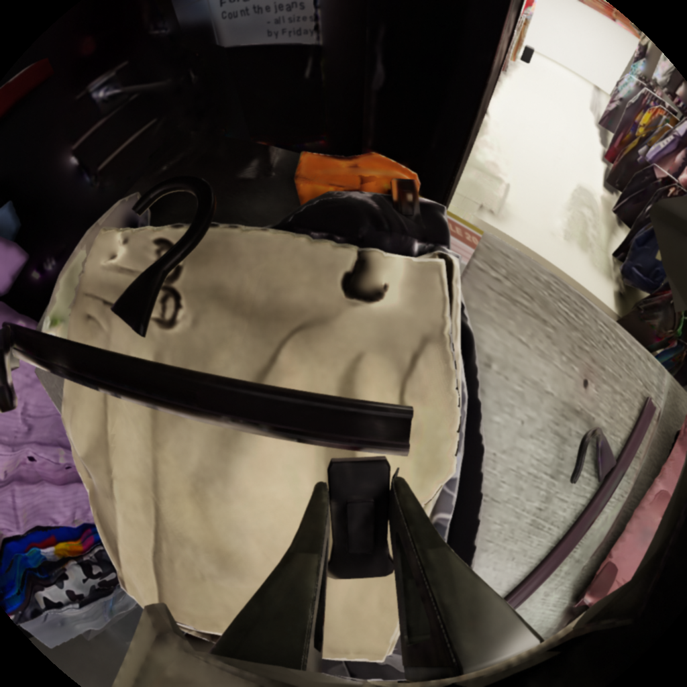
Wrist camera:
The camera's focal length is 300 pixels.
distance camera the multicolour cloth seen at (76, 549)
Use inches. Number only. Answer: 11.9
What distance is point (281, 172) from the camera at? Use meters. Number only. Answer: 0.313
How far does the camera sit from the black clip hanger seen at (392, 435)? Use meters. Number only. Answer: 0.120
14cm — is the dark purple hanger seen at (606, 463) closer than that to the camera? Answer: No.
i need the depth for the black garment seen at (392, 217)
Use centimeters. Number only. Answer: 20.4
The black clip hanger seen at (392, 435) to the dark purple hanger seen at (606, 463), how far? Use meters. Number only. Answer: 0.283
